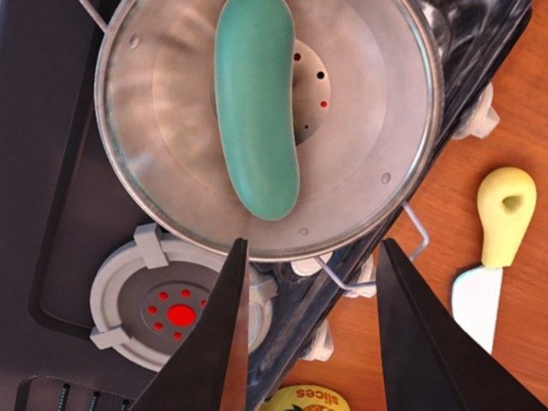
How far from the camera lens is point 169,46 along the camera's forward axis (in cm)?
13.8

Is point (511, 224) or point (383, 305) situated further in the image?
point (511, 224)

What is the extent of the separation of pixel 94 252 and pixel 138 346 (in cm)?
5.4

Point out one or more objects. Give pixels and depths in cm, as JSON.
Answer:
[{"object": "cucumber", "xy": [257, 68], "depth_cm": 12.2}, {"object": "toy knife", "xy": [509, 205], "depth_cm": 21.9}]

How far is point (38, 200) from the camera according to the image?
0.178m

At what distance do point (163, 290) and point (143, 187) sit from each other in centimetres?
7.3

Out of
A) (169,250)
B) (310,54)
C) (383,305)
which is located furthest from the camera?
(169,250)

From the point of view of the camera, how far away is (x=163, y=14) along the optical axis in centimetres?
12.7

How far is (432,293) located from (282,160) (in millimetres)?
67

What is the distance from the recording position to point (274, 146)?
0.134 m

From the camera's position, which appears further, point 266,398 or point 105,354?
point 266,398

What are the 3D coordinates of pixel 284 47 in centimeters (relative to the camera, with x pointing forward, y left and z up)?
(12.3, -0.3, 4.3)

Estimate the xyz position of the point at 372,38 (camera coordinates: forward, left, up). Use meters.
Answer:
(0.136, -0.030, 0.050)

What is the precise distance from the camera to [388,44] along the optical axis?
13.3 centimetres

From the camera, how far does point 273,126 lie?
0.131 metres

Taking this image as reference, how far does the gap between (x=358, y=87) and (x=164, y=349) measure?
0.153 metres

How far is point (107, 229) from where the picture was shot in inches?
7.45

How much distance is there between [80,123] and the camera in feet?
0.541
